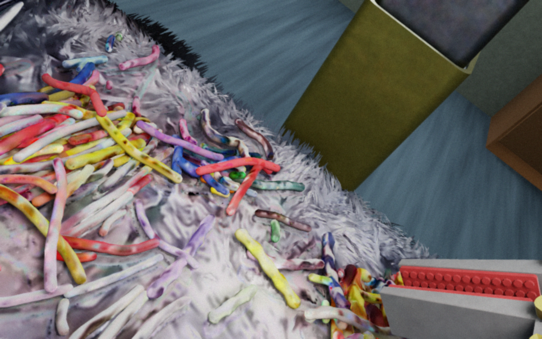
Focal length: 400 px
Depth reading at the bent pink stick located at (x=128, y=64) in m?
Around 0.347m.
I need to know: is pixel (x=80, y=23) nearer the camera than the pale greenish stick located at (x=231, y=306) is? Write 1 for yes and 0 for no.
0
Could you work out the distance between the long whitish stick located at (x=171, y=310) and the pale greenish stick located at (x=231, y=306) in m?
Estimated: 0.037m.
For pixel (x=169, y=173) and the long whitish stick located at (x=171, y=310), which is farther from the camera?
Pixel (x=169, y=173) sits farther back.
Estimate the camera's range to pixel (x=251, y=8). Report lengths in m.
It's 2.086m away.
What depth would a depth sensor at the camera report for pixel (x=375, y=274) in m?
0.329m or so.
